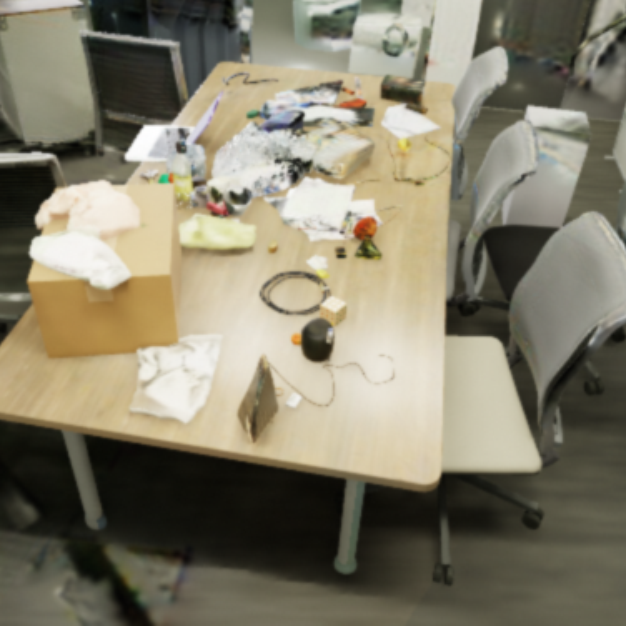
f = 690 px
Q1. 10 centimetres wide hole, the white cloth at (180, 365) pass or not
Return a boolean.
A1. false

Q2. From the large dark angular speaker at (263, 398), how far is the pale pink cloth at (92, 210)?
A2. 72 centimetres

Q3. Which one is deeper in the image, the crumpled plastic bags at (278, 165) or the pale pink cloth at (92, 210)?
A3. the crumpled plastic bags

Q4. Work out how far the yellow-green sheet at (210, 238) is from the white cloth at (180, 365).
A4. 55 centimetres

